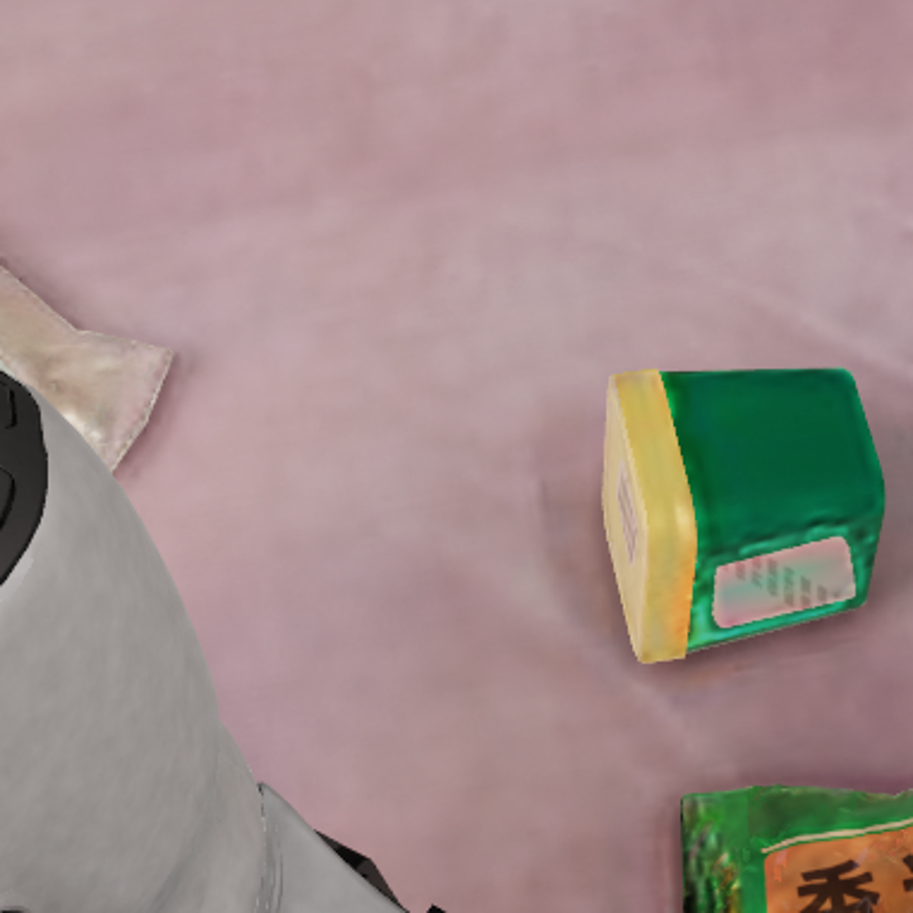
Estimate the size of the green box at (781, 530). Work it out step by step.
Actual span ≈ 8.5 cm
Edge pixels: (766, 369), (790, 625)
Apparent span = √((790 - 766)² + (625 - 369)²) = 257 px
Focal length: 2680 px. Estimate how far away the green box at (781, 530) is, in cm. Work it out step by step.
Depth = focal length · actual span / apparent span = 2680 · 8.5 / 257 = 88.6 cm
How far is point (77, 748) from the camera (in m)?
0.400
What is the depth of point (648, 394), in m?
0.837
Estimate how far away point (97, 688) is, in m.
0.399
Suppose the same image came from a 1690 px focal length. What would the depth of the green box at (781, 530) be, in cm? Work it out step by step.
Depth = focal length · actual span / apparent span = 1690 · 8.5 / 257 = 55.9 cm
